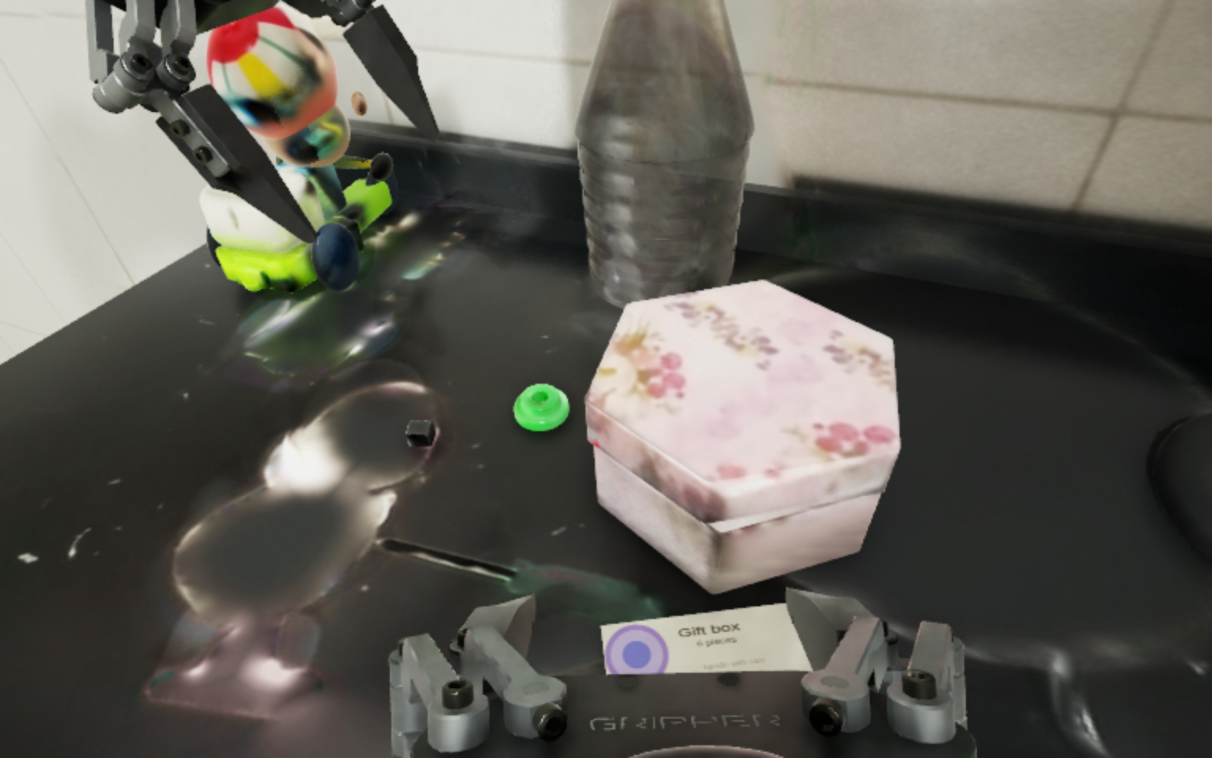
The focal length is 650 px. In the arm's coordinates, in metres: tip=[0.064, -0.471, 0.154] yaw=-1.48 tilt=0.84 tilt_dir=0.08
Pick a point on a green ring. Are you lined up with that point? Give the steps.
Green ring: pixel (543, 414)
Going straight down, the gripper lands at: (654, 682)
Gap right in the picture ≈ -0.055 m
Gap up in the picture ≈ 0.152 m
Picture right, in the arm's axes = (cos(yaw), sin(yaw)) = (cos(-1.48), sin(-1.48)) = (0.091, -0.996)
Picture up, in the arm's axes = (-sin(yaw), cos(yaw)) = (0.996, 0.091)
Move = gap right * picture right + gap up * picture up = -0.055 * (0.091, -0.996) + 0.152 * (0.996, 0.091) = (0.146, 0.069) m
New position = tip + move = (0.064, -0.471) + (0.146, 0.069) = (0.210, -0.402) m
Length of the move = sqrt(0.146^2 + 0.069^2) = 0.161 m
Lined up (within 0.02 m)? 0.161 >= 0.02, so no
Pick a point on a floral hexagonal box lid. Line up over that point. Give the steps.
Floral hexagonal box lid: pixel (775, 378)
Going straight down, the gripper lands at: (654, 682)
Gap right in the picture ≈ 0.062 m
Gap up in the picture ≈ 0.107 m
Picture right, in the arm's axes = (cos(yaw), sin(yaw)) = (cos(-1.48), sin(-1.48)) = (0.091, -0.996)
Picture up, in the arm's axes = (-sin(yaw), cos(yaw)) = (0.996, 0.091)
Move = gap right * picture right + gap up * picture up = 0.062 * (0.091, -0.996) + 0.107 * (0.996, 0.091) = (0.112, -0.052) m
New position = tip + move = (0.064, -0.471) + (0.112, -0.052) = (0.176, -0.523) m
Length of the move = sqrt(0.112^2 + (-0.052)^2) = 0.123 m
Lined up to begin with (within 0.02 m)? 0.123 >= 0.02, so no
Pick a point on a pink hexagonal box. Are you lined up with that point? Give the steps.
Pink hexagonal box: pixel (829, 529)
Going straight down, the gripper lands at: (654, 682)
Gap right in the picture ≈ 0.081 m
Gap up in the picture ≈ 0.054 m
Picture right, in the arm's axes = (cos(yaw), sin(yaw)) = (cos(-1.48), sin(-1.48)) = (0.091, -0.996)
Picture up, in the arm's axes = (-sin(yaw), cos(yaw)) = (0.996, 0.091)
Move = gap right * picture right + gap up * picture up = 0.081 * (0.091, -0.996) + 0.054 * (0.996, 0.091) = (0.061, -0.076) m
New position = tip + move = (0.064, -0.471) + (0.061, -0.076) = (0.125, -0.547) m
Length of the move = sqrt(0.061^2 + (-0.076)^2) = 0.097 m
Lined up (within 0.02 m)? 0.097 >= 0.02, so no
